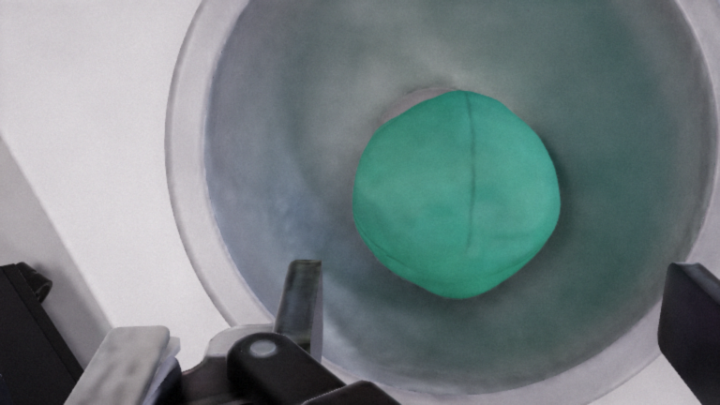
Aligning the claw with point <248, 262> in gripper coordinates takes 2.5 inches left and 0.5 inches down.
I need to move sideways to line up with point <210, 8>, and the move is 2.8 inches left.
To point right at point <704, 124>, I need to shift 2.7 inches right and 1.1 inches up.
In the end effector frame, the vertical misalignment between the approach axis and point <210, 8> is 2.4 inches up.
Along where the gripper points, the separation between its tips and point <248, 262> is 1.5 inches.
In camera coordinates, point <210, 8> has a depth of 7.8 inches.
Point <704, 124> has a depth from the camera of 8.0 inches.
